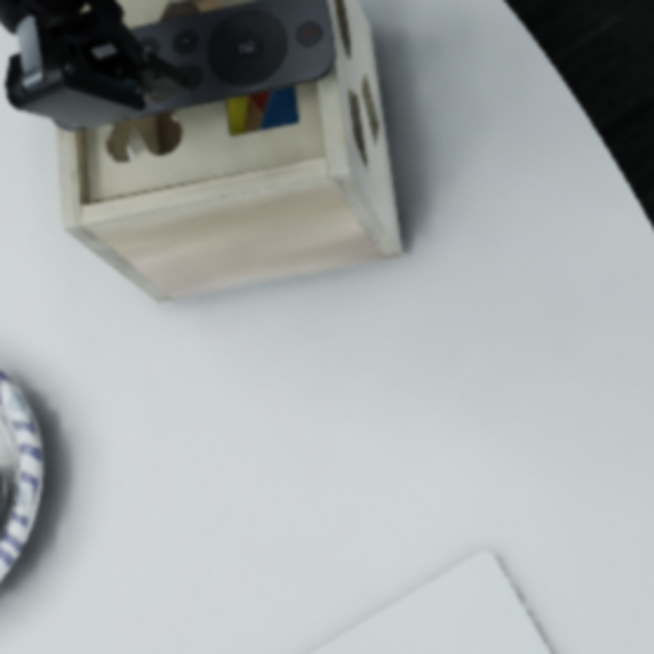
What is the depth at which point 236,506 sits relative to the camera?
2.683ft

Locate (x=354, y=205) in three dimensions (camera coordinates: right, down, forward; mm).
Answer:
(13, -59, 741)

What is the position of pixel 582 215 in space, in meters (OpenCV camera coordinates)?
(0.136, -0.060, 0.813)

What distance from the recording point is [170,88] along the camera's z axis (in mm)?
663

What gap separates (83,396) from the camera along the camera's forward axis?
2.794ft

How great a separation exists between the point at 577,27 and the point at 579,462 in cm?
98.0

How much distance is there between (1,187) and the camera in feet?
2.935

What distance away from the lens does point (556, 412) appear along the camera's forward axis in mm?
792

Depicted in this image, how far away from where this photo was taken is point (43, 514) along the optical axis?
84.1 cm

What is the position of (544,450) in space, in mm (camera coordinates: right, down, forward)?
(111, 62, 789)

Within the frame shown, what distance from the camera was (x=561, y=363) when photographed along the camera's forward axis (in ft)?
2.616

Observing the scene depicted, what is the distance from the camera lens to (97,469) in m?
0.840

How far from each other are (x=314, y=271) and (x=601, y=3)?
0.946 m

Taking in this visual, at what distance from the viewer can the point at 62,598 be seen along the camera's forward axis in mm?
827

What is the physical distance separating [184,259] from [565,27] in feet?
3.247
